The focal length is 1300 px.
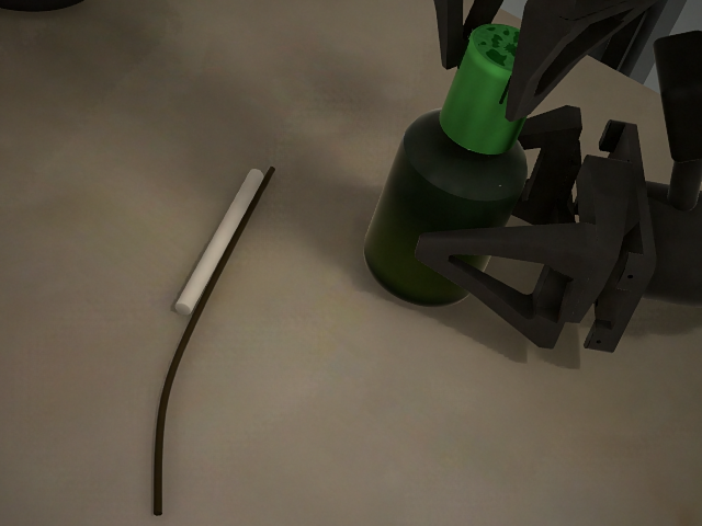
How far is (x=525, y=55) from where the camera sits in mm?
513

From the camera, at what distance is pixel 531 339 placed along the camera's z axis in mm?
612

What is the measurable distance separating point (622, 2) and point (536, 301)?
6.19 inches

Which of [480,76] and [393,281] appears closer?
[480,76]

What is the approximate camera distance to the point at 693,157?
0.567 metres

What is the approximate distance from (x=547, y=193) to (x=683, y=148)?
10.6 cm

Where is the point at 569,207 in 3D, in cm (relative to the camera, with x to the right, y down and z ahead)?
(11.2, -2.8, 66.6)

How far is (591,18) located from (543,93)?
0.065 m

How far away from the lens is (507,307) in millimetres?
606

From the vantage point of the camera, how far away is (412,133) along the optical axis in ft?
1.949

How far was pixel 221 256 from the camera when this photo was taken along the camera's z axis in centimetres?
62.1

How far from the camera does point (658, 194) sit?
613 mm

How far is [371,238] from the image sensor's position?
2.073ft

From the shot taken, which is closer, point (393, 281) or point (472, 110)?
point (472, 110)

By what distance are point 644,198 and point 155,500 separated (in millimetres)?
261

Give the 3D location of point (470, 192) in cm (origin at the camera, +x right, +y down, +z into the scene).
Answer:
(5.3, -3.1, 57.9)

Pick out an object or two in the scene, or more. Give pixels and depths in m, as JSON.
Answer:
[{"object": "white stick", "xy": [216, 246], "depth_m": 0.619}, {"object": "long dark brown rod", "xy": [202, 300], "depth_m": 0.599}]
